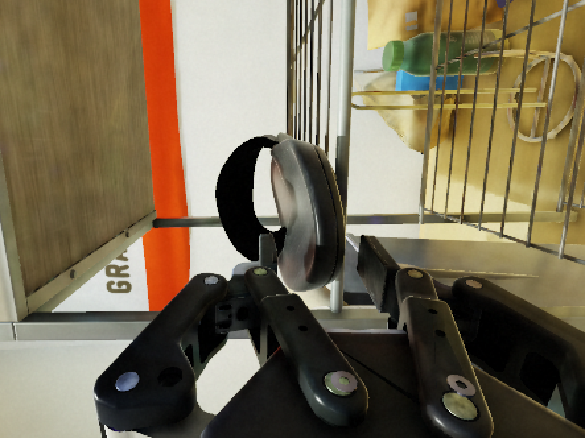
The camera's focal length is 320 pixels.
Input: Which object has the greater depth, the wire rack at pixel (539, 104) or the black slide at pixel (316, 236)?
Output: The wire rack is farther.
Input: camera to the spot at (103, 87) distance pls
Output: Looks like 29.8 centimetres.
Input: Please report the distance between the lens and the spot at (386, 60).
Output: I'd estimate 68.5 centimetres.
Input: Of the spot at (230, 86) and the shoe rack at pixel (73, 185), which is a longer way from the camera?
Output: The more distant is the spot at (230, 86).
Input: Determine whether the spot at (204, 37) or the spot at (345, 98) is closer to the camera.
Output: the spot at (345, 98)
